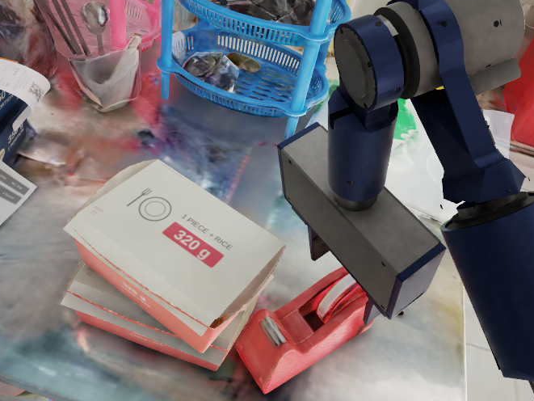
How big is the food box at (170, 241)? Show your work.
True size ≈ 19.2 cm
Edges: (101, 187), (249, 304)
Size in pixels = √((249 - 101)² + (304 - 187)²) = 189 px
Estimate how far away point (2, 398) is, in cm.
99.3
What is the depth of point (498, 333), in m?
0.259
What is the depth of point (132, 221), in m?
0.465
